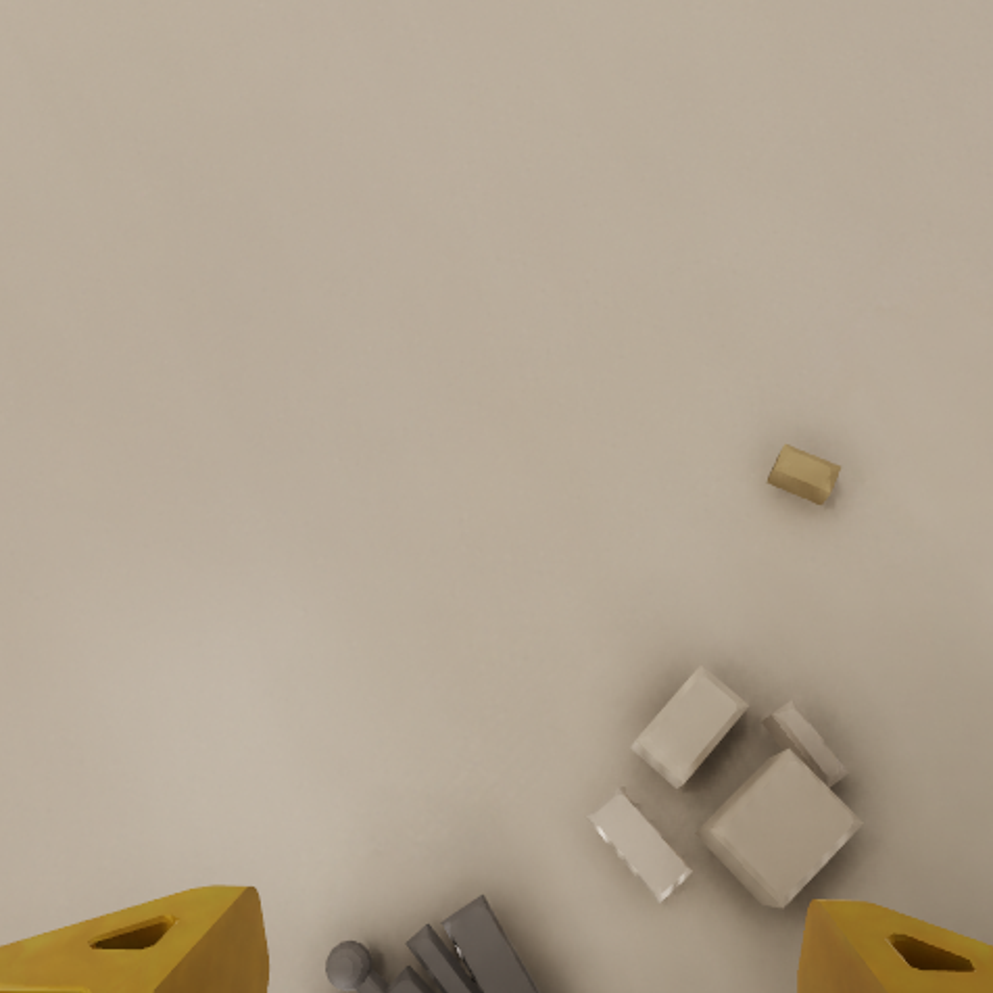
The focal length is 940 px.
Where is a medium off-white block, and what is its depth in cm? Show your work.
Pixel: (699, 706)
Opposite edges: (655, 767), (725, 684)
Size in the image = √((725 − 655)² + (767 − 684)²) = 109 px
Physical size ≈ 1.8 cm
Distance = focal length × physical size / size in the image = 940 × 1.8 / 109 = 15.5 cm
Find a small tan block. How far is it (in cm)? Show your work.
Pixel: (812, 482)
Opposite edges: (776, 463), (834, 487)
Size in the image = √((834 − 776)² + (487 − 463)²) = 63 px
Physical size ≈ 1.1 cm
Distance = focal length × physical size / size in the image = 940 × 1.1 / 63 = 16.4 cm
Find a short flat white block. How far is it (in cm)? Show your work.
Pixel: (620, 808)
Opposite edges: (601, 801), (676, 886)
Size in the image = √((676 − 601)² + (886 − 801)²) = 113 px
Physical size ≈ 1.8 cm
Distance = focal length × physical size / size in the image = 940 × 1.8 / 113 = 15.0 cm
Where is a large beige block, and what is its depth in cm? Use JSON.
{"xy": [779, 829], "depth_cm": 14.2}
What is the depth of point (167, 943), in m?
0.078
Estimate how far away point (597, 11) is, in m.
0.218
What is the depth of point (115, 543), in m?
0.178
